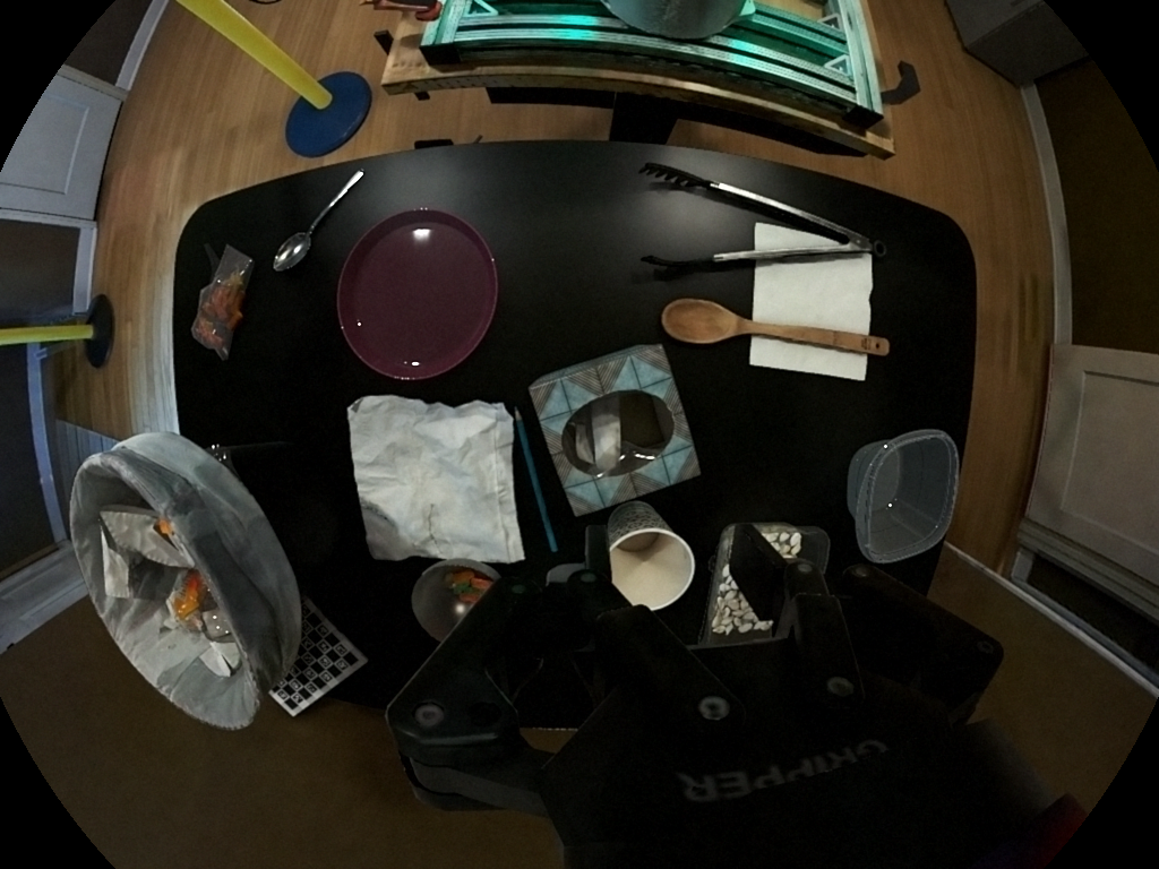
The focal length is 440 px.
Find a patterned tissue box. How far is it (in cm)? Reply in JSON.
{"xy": [647, 416], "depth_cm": 47.3}
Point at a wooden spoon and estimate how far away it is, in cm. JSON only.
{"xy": [704, 324], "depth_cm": 44.7}
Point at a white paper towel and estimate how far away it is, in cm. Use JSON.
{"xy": [797, 297], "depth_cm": 44.5}
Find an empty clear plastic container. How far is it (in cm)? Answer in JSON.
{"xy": [919, 512], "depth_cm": 45.7}
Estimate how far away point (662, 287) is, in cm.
44.7
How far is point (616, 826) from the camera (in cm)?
4.4
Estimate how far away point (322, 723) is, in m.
0.510
